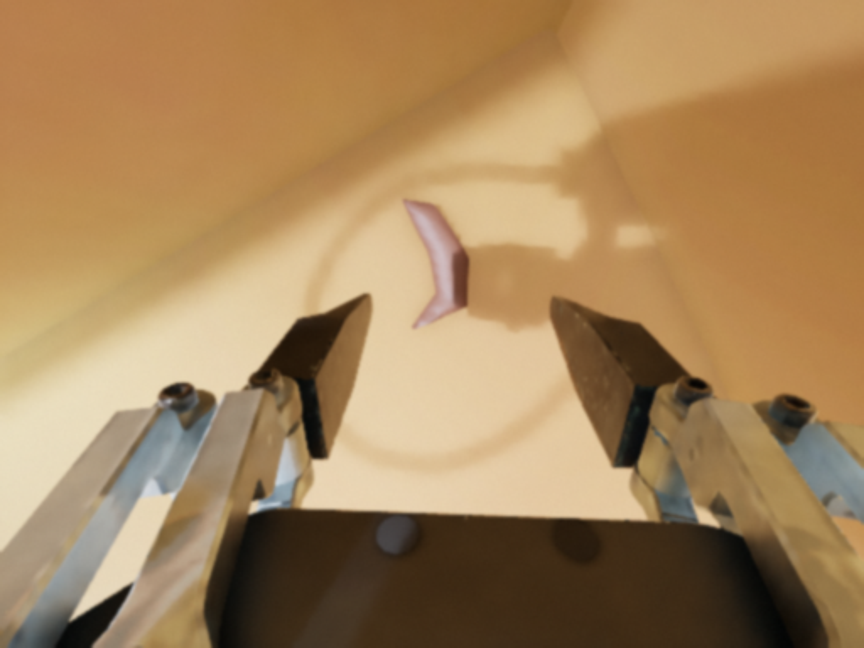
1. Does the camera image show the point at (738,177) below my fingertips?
No.
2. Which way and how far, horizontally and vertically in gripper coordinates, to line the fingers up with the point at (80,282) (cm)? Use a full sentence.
In the gripper's own frame, pointing the fingers straight at the point at (80,282) calls for a shift of 17.9 centimetres left and 1.5 centimetres down.
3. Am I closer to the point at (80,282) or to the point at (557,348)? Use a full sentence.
The hand is nearer to either the point at (80,282) or the point at (557,348), and that one is the point at (557,348).
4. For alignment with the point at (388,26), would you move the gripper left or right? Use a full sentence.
To bring the tool in line with the point at (388,26), nudge it left.
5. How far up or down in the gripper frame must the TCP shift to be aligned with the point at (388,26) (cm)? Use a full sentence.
Relative to where the jaws point in the wrist view, the point at (388,26) is 8.1 centimetres up.
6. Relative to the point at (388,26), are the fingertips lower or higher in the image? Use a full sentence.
In the image, the fingertips appear lower than the point at (388,26).
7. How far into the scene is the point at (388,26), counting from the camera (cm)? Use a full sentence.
The camera sees the point at (388,26) at a depth of 13.0 centimetres.
